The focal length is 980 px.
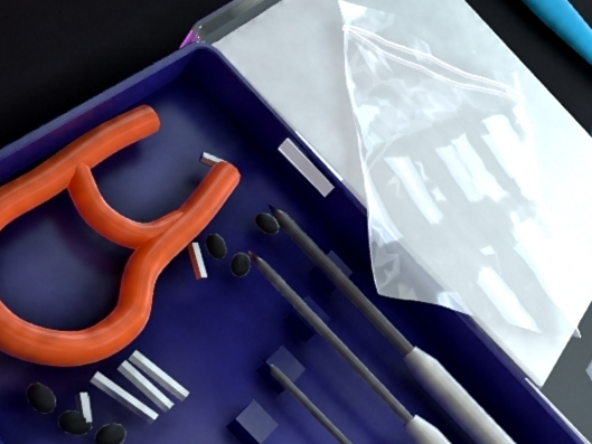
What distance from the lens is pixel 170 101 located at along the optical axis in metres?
0.164

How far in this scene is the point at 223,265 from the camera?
0.501ft

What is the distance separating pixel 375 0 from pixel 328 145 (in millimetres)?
42

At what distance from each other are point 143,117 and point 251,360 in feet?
0.130

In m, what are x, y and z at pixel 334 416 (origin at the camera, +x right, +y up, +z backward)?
(0.006, -0.030, -0.148)

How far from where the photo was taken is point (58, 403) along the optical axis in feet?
0.422

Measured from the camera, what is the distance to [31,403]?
124 millimetres

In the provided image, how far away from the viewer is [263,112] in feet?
0.535

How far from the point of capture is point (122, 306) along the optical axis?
0.134 meters

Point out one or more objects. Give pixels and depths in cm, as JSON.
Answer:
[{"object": "small clear plastic bag", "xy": [466, 112], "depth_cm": 18.3}]

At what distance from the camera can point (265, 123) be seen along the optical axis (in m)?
0.164

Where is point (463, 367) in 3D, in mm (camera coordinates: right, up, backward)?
(29, -25, -166)

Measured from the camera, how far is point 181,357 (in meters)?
0.141

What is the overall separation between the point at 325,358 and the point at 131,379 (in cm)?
3.4
